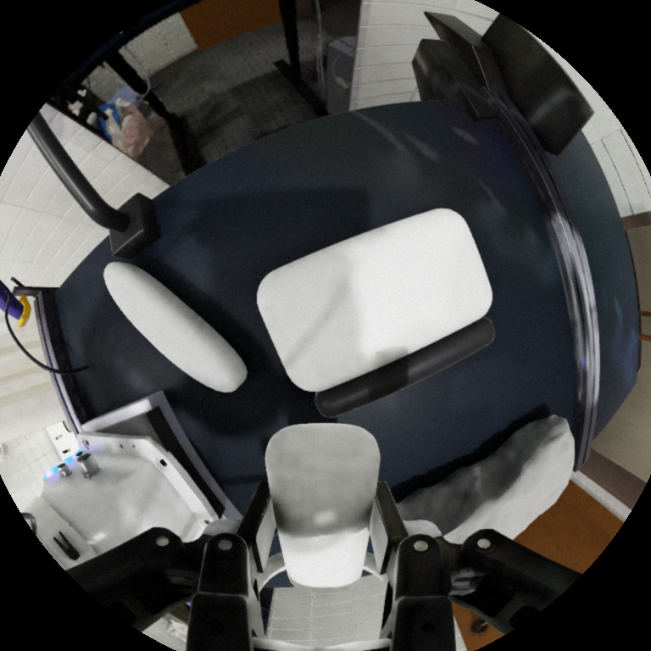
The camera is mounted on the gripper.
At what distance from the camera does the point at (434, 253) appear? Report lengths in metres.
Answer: 0.151
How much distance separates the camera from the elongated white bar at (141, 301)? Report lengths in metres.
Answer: 0.168
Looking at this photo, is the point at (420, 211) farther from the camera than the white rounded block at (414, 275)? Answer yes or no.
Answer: yes
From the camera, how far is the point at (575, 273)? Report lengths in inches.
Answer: 6.9
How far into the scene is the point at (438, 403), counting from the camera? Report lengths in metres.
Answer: 0.212
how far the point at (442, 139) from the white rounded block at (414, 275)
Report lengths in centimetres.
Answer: 18.0
